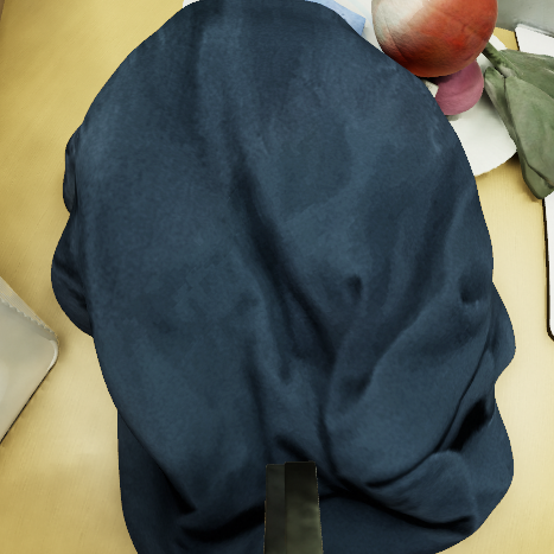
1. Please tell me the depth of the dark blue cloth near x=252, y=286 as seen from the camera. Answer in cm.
About 16.7 centimetres.
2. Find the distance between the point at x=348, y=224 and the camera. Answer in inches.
About 6.2 inches.
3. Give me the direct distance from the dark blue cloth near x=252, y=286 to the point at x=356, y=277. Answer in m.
About 0.041 metres.
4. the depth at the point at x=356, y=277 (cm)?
About 15.2 centimetres.
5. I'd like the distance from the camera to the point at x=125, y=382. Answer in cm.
About 15.1 centimetres.
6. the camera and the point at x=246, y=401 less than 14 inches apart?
Yes.
